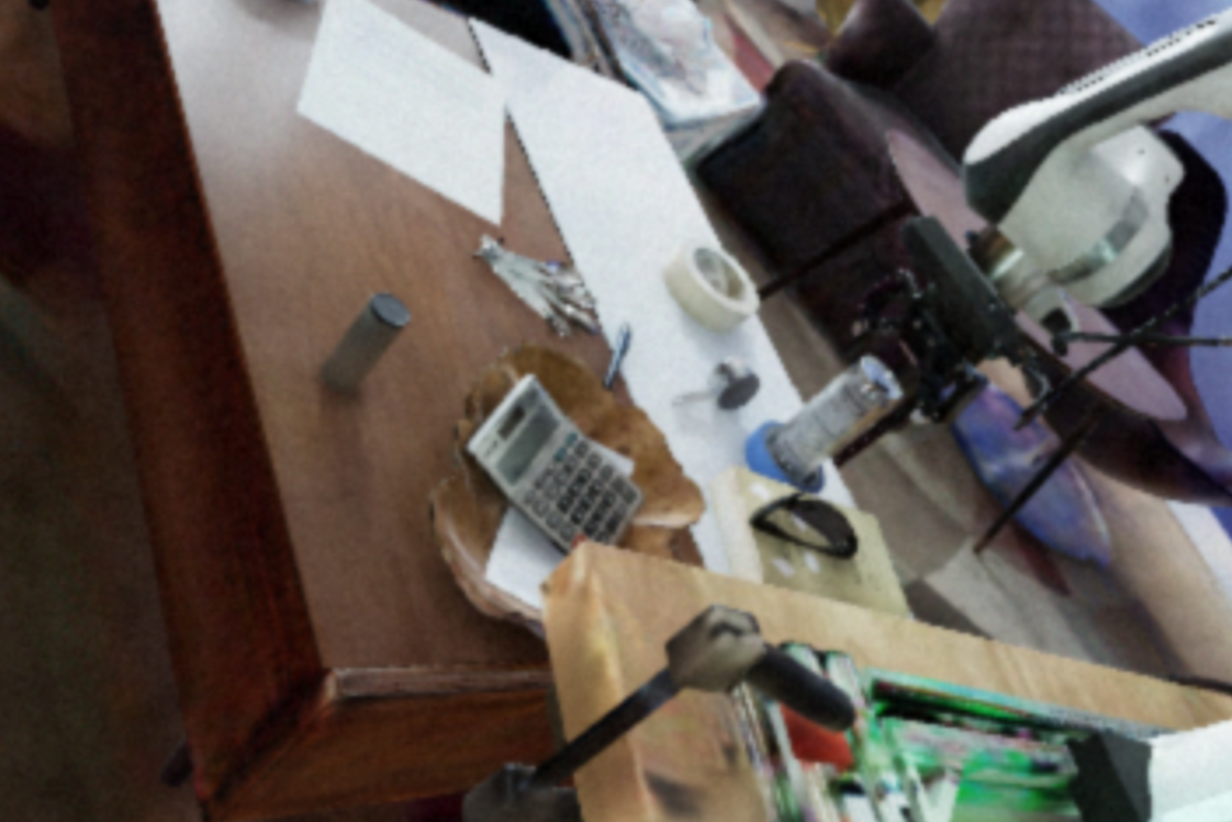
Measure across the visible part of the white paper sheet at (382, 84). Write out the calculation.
Physical span: about 21.5 cm
Endpoints: (315, 45), (503, 153)
Span in the image = sqrt((503 - 315)^2 + (153 - 45)^2) = 217 px
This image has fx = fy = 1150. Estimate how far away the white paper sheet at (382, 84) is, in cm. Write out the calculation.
Depth = focal length * physical span / span in the image = 1150 * 21.5 / 217 = 113.9 cm
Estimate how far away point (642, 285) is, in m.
1.267
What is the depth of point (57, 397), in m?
1.190
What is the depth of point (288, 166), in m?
0.989
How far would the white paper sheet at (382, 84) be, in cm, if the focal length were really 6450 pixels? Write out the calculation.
Depth = focal length * physical span / span in the image = 6450 * 21.5 / 217 = 639.1 cm
